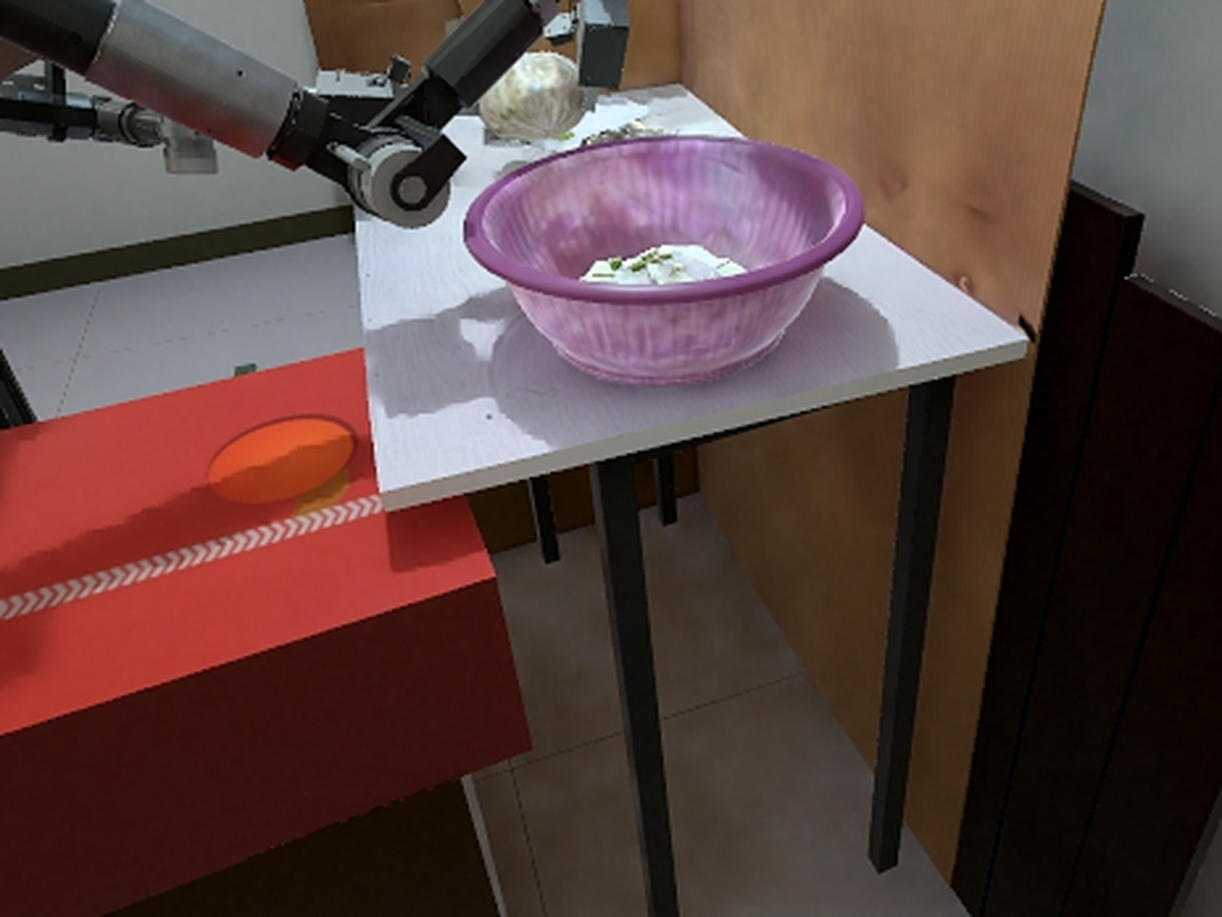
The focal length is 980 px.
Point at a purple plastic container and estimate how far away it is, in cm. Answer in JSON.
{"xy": [580, 220], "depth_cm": 91.0}
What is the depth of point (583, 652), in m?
1.626
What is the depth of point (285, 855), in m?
0.733
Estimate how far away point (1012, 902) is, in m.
1.132
